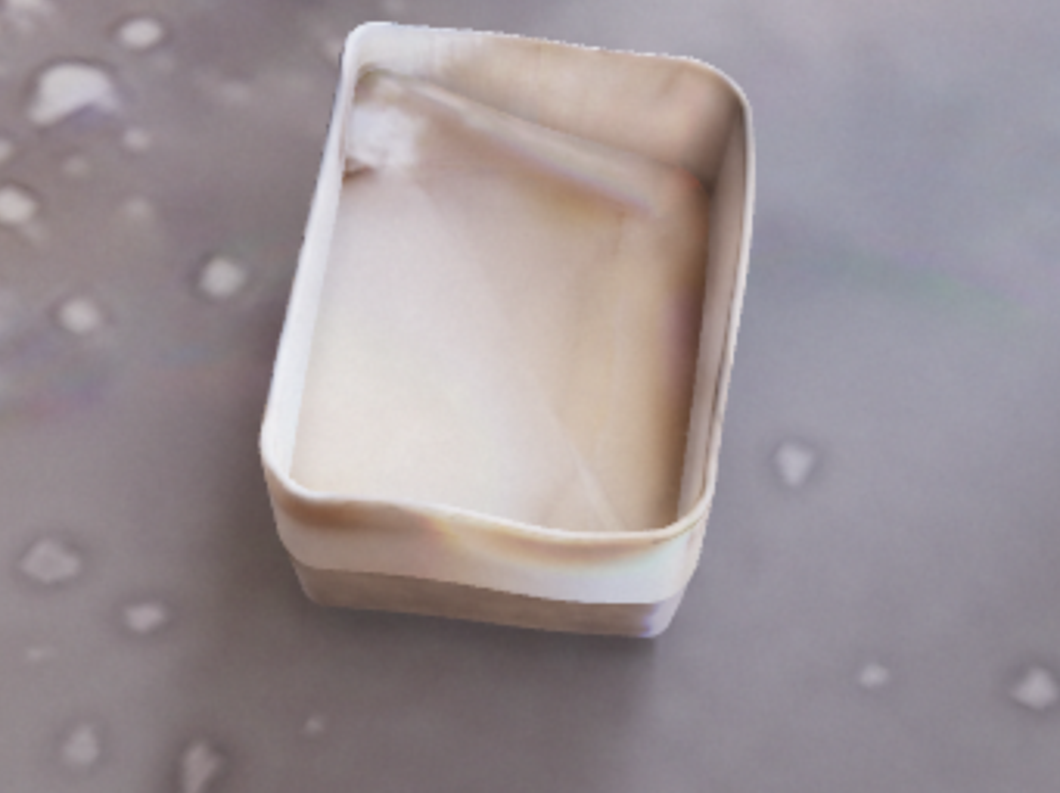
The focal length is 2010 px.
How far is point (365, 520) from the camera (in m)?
0.496
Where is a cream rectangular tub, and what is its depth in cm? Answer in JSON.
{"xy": [548, 259], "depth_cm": 57.8}
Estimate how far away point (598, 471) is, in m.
0.553
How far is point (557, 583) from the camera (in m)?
0.508
